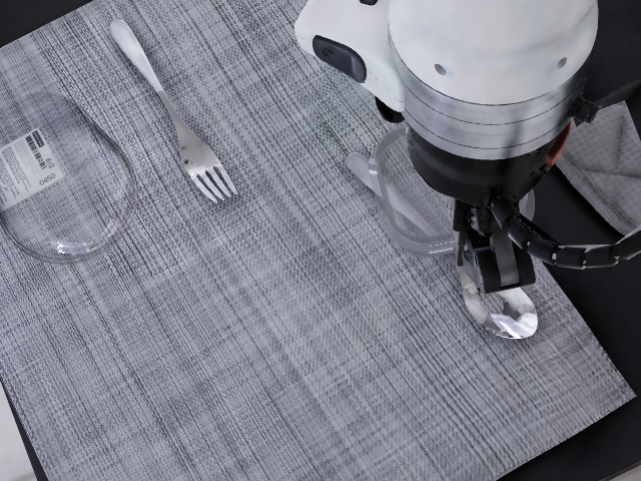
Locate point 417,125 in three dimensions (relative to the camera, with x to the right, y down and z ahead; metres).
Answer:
(0.043, -0.051, 0.570)

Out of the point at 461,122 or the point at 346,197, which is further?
the point at 346,197

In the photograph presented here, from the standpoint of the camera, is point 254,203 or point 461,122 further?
point 254,203

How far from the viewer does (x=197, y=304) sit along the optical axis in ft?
2.70

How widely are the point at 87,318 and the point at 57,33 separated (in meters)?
0.22

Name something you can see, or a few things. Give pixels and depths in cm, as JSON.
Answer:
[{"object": "clear stemless glass", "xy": [47, 153], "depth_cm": 84.7}, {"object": "fork", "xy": [201, 154], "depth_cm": 86.6}]

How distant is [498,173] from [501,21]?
12.7cm

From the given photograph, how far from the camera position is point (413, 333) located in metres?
0.80

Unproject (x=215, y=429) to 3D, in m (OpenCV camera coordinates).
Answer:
(-0.064, 0.116, 0.788)

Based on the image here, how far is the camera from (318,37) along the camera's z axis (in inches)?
22.76

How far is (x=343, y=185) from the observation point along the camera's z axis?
85.2 cm

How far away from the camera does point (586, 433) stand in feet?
2.52

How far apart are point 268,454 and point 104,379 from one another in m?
0.12

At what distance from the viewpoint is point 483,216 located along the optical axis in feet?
2.06

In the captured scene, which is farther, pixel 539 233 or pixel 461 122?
pixel 539 233

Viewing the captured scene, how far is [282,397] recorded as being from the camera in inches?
31.24

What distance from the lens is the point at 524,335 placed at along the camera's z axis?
780 mm

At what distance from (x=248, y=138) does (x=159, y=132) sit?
0.06 meters
